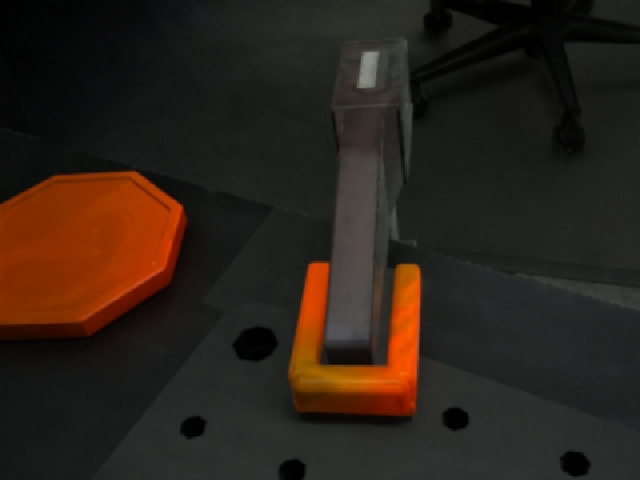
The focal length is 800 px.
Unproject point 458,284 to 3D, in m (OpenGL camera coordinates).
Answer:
(0.037, -0.012, -0.213)

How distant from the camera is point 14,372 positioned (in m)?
0.209

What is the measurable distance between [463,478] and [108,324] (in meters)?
0.107

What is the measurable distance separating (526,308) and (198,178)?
143.8cm

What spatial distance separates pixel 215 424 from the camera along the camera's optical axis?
0.175 meters

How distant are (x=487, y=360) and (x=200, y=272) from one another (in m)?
0.085

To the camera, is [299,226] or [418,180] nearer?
[299,226]

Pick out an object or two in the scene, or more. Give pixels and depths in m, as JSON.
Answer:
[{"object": "orange octagonal lid", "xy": [114, 227], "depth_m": 0.237}]

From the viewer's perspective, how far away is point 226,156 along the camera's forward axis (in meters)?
1.646

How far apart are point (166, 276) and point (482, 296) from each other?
8.7cm

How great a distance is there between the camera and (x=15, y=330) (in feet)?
0.699

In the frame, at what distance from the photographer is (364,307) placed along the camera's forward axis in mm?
167

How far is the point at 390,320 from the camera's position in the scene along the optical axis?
17.7cm

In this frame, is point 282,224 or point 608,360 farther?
point 282,224

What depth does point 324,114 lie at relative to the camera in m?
1.717

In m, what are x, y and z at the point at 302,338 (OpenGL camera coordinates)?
(-0.004, -0.021, -0.172)

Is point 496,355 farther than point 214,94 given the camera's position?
No

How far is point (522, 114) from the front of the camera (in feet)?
5.362
